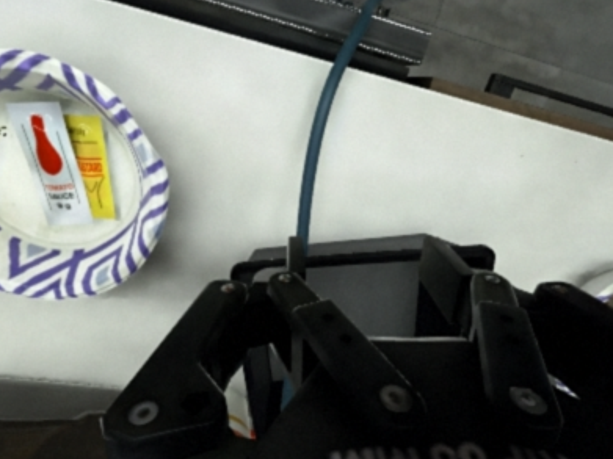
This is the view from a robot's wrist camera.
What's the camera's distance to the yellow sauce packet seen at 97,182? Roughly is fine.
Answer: Roughly 23 centimeters.
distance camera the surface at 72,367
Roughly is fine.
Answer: Roughly 29 centimeters.
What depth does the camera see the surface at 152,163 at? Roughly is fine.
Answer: Roughly 20 centimeters.
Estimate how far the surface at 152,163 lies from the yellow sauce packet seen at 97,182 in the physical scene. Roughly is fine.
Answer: Roughly 6 centimeters.
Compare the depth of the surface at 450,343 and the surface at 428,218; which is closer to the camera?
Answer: The surface at 450,343.
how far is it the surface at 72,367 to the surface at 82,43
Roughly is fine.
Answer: Roughly 25 centimeters.
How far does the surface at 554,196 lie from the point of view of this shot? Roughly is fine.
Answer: Roughly 29 centimeters.
